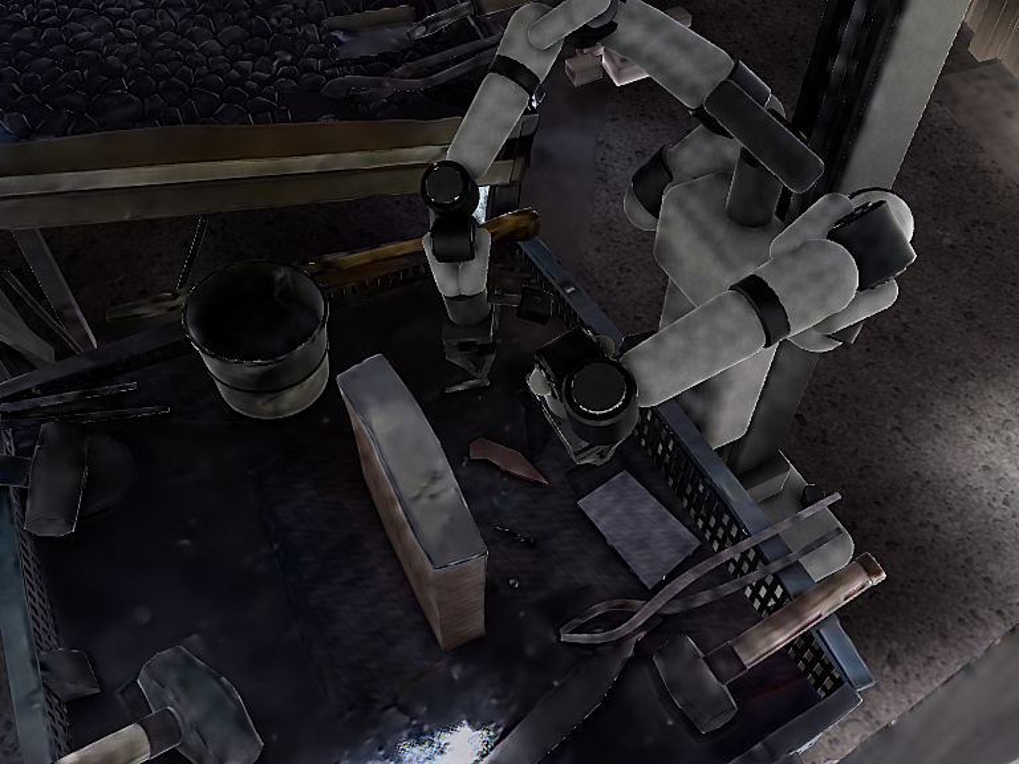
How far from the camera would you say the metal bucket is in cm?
139.7
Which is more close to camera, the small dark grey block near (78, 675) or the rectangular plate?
small dark grey block
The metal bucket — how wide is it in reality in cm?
20.3
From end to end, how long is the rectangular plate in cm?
16.2
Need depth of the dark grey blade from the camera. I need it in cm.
119.3
